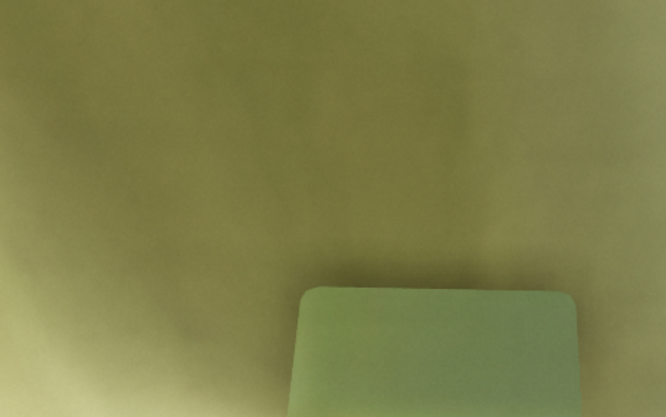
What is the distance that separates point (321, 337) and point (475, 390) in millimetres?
11

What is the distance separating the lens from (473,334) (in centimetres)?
8.9

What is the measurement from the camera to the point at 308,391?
8.6 centimetres

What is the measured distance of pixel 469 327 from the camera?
0.292 feet

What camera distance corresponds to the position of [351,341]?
0.089 metres

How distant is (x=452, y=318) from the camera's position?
0.294ft

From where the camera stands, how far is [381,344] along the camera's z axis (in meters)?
0.088

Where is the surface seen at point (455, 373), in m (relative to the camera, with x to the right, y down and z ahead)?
(0.008, 0.011, 0.086)

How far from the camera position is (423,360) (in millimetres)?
87

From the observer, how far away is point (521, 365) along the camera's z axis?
0.284 feet

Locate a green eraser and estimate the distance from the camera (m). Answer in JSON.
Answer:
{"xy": [455, 411], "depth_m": 0.084}

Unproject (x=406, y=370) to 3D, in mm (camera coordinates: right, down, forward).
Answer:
(5, 11, 87)
